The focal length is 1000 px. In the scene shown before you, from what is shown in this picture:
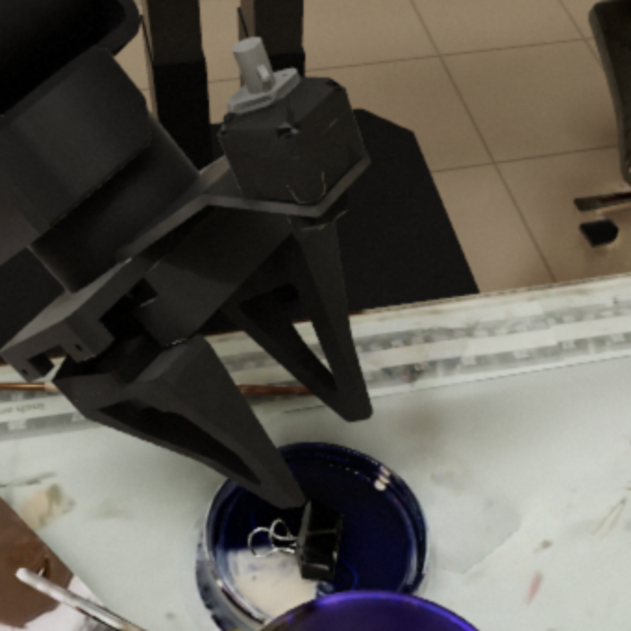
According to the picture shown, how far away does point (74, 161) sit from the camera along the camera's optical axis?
29.2cm

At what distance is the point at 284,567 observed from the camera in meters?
0.383

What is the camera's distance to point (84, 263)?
0.309 meters

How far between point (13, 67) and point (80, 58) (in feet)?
0.066

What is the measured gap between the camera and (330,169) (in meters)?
0.255

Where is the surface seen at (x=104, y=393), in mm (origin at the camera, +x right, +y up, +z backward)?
(-66, -25, -317)

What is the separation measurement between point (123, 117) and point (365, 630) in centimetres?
16.7

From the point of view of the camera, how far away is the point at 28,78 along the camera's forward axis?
0.310 metres

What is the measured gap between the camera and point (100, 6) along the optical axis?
1.060 ft

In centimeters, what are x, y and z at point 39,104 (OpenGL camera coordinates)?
(-7.5, 5.6, -28.8)

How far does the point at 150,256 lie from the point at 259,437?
0.220ft

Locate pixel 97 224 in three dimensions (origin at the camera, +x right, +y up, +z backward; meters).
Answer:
(-0.063, 0.025, -0.303)

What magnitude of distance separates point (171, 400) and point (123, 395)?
0.020m

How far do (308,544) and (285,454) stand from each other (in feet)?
0.174

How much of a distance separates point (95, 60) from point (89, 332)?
3.03 inches

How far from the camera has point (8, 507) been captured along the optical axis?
0.391m

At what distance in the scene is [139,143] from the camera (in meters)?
0.300

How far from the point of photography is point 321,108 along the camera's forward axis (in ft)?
0.815
